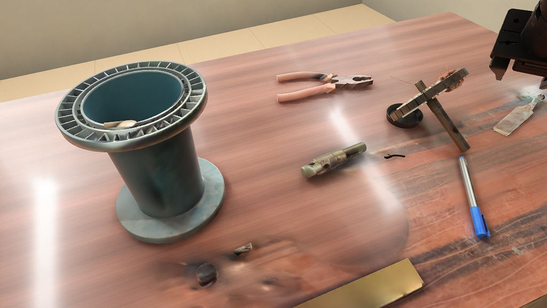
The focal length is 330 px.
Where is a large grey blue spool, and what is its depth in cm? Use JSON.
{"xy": [162, 206], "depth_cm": 41.0}
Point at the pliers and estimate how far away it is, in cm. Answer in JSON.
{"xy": [329, 88], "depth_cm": 64.0}
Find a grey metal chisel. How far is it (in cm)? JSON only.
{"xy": [502, 126], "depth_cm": 55.6}
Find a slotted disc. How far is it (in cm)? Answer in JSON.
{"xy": [444, 82], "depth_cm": 46.1}
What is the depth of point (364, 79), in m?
0.670
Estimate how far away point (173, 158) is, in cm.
36.8
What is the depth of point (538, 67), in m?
0.377
